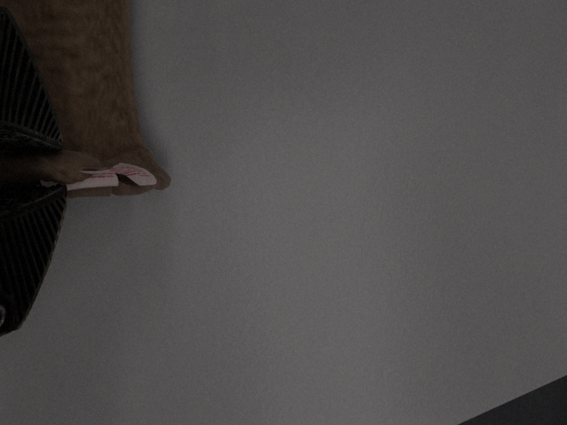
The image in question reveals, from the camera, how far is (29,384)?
26.1 centimetres

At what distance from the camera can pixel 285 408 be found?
1.076ft

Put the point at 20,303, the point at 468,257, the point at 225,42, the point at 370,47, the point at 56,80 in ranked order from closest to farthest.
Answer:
the point at 20,303
the point at 56,80
the point at 225,42
the point at 370,47
the point at 468,257

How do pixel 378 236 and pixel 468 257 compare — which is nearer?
pixel 378 236

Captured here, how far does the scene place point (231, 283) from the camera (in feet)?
1.009

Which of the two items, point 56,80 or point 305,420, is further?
point 305,420

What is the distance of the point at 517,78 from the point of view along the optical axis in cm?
41.1

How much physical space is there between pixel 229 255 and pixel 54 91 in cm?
11.4

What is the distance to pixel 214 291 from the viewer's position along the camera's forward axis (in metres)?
0.303

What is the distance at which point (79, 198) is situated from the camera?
26.7 centimetres

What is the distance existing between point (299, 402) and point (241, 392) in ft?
0.112

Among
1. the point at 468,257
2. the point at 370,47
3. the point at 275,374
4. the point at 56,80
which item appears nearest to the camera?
the point at 56,80

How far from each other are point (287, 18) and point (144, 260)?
12.6cm

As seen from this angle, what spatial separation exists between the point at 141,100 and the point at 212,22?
4.7cm

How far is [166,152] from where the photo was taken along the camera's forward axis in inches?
11.28

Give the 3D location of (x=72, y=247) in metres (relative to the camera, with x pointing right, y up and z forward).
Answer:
(-0.080, -0.013, 0.267)

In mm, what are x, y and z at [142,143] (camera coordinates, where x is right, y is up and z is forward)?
(-54, 26, 269)

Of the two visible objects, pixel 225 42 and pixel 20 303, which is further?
pixel 225 42

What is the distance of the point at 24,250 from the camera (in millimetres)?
165

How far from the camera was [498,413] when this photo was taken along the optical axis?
1.688m

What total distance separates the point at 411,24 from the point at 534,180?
0.443ft

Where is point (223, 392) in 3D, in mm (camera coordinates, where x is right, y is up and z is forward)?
(-27, -80, 308)

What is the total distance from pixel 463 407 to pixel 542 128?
177mm
